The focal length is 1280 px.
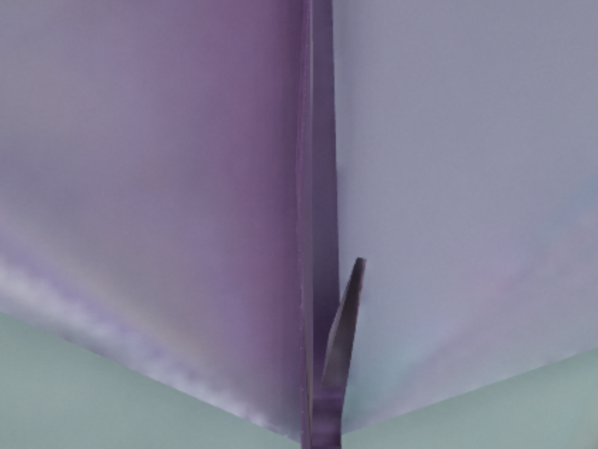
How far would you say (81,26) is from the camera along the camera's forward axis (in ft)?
0.407

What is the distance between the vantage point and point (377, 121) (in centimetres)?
12.6

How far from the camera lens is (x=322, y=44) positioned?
0.090 m

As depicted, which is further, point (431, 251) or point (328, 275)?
point (431, 251)

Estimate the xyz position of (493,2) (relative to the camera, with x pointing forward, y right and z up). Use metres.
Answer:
(0.121, 0.019, 0.021)

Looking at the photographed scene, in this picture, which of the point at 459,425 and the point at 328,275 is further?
the point at 459,425

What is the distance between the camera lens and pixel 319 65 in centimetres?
8.8

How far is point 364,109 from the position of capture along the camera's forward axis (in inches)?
4.95

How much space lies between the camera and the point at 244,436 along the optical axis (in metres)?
0.142

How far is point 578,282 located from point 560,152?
15 millimetres

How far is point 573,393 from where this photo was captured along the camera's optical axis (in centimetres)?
13.8

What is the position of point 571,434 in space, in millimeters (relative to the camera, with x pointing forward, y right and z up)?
(140, 30, -23)

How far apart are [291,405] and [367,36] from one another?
41 millimetres

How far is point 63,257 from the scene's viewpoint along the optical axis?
0.437 ft

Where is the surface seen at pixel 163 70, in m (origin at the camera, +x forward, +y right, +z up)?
(0.125, -0.013, 0.015)

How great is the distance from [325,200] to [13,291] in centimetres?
6.6

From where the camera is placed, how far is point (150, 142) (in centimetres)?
12.8

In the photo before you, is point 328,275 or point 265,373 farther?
point 265,373
